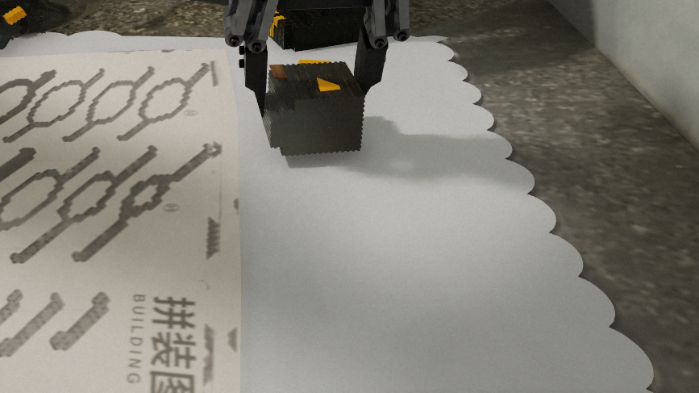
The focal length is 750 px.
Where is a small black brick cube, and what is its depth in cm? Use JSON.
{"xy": [303, 99], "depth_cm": 43.2}
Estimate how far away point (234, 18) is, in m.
0.40
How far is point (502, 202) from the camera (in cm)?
42.7
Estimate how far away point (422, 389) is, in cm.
31.1
